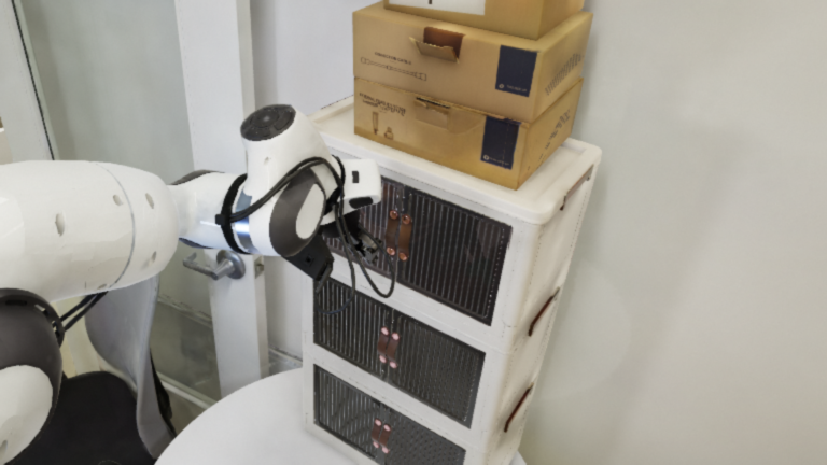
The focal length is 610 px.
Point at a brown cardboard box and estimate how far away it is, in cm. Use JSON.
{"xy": [488, 144], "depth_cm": 92.3}
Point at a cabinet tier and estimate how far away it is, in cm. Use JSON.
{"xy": [462, 406], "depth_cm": 115.9}
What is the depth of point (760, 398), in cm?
124.9
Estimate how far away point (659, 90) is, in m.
1.068
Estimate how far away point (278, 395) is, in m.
1.595
